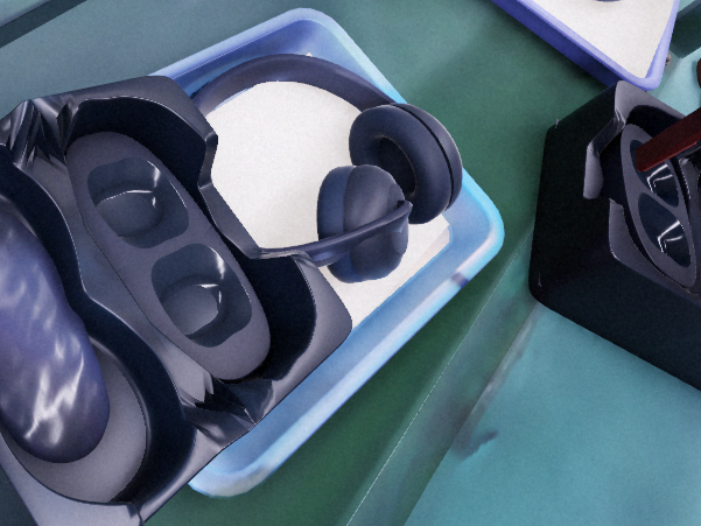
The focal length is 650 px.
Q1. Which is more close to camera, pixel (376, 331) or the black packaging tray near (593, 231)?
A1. pixel (376, 331)

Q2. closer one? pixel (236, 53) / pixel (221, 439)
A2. pixel (221, 439)

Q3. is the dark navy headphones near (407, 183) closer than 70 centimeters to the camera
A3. yes

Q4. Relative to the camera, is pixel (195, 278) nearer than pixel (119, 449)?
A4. no

